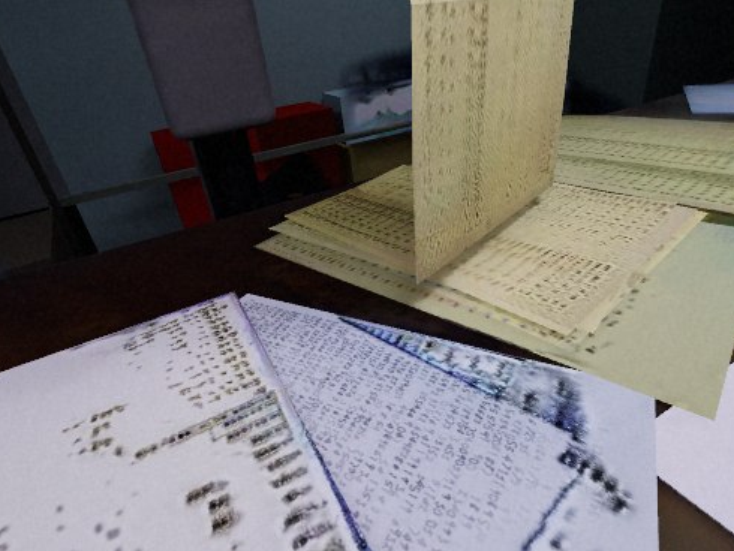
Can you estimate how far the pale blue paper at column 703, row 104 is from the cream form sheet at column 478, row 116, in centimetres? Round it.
about 56 cm
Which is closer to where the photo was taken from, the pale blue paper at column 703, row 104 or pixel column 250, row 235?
pixel column 250, row 235
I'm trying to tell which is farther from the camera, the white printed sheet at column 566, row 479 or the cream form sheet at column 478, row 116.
the cream form sheet
